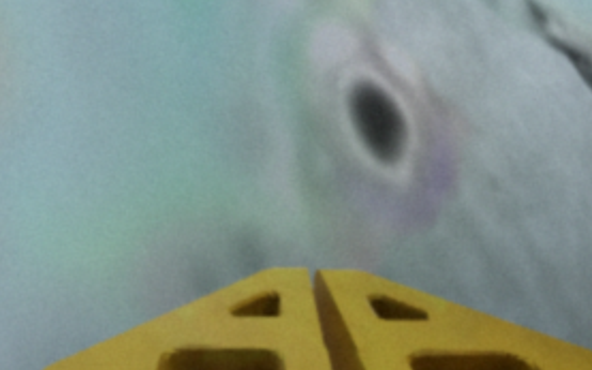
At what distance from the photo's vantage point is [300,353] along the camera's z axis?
73 millimetres

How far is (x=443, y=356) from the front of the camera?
7.6 centimetres

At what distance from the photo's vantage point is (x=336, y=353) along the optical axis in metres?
0.08

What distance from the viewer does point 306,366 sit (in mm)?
71

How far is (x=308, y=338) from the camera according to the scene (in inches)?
3.00

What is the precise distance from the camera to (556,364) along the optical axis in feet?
0.24
